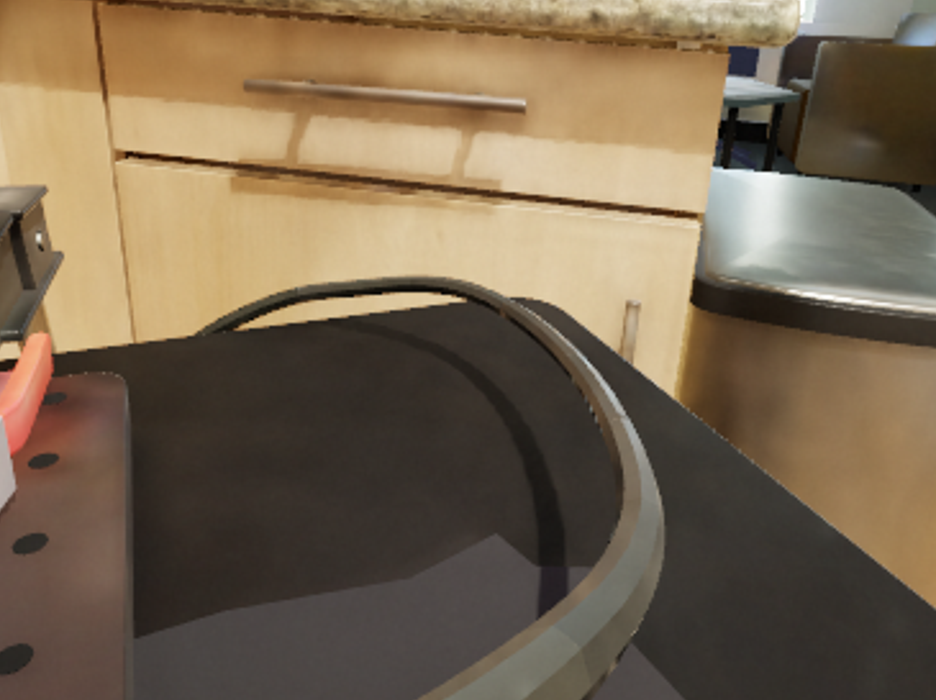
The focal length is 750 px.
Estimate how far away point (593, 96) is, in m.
0.53
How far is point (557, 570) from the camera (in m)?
0.14
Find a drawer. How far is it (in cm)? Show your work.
Pixel: (503, 116)
Endpoints: (105, 67), (717, 132)
Span in pixels = √((717 − 105)² + (132 − 67)²) = 615 px
True span ≈ 46.2 cm
Distance = focal length × true span ÷ span in pixels = 750 × 46.2 ÷ 615 = 56.3 cm
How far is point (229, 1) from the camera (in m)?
0.52
